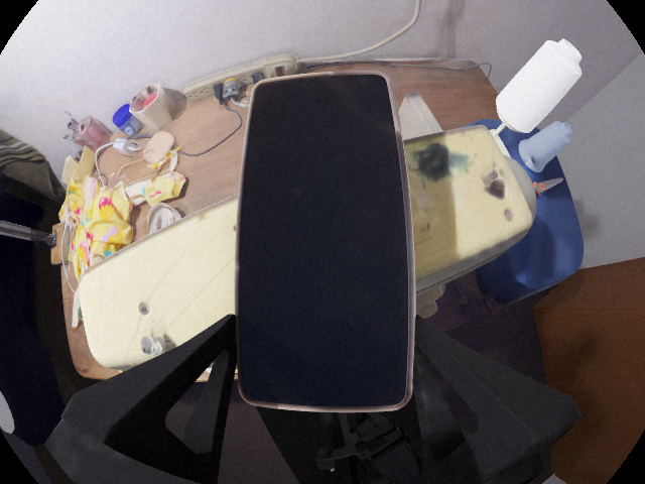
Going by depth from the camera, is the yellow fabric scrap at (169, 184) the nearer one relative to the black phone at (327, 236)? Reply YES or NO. NO
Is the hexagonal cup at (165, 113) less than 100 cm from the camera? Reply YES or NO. YES
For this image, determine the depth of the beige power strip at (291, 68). 46.7 cm
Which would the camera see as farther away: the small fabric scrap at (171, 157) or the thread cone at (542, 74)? the small fabric scrap
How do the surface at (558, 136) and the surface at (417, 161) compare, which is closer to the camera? the surface at (417, 161)
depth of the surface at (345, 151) 11.2 cm
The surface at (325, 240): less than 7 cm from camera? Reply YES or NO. NO
